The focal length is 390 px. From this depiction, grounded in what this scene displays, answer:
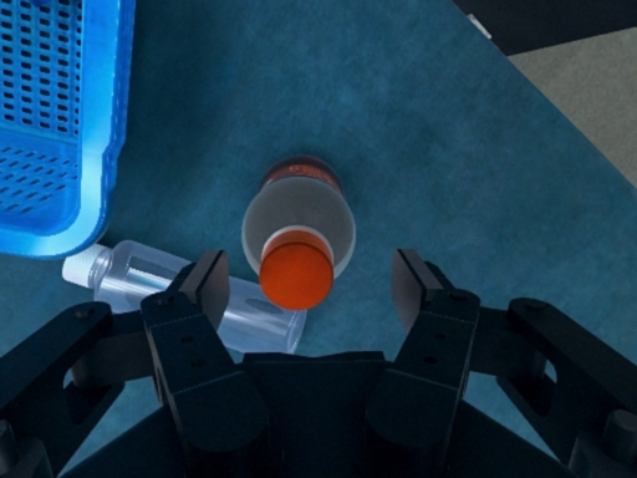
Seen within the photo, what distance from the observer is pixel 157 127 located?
0.287m

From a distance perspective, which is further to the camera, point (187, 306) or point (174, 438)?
point (187, 306)

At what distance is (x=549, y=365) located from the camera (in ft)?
1.196

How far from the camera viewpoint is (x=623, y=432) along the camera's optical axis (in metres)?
0.066

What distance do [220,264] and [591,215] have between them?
312mm

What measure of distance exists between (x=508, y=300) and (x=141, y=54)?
0.345m

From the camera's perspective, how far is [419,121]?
0.290 metres

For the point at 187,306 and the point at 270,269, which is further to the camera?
the point at 270,269

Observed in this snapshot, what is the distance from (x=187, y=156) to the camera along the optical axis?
0.964 ft

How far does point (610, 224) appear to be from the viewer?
0.321 metres

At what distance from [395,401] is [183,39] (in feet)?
0.926

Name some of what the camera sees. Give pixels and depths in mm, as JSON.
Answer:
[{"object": "blue basket", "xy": [79, 208], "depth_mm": 199}]

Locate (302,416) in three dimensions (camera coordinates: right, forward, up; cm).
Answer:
(-0.3, 6.9, -3.1)

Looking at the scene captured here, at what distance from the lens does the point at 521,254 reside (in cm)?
32.7

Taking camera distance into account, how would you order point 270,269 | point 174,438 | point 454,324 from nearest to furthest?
point 174,438 < point 454,324 < point 270,269

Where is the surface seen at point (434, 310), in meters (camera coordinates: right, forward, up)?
(0.030, 0.102, -0.019)

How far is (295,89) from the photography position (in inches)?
11.05

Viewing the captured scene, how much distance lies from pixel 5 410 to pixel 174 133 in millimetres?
248
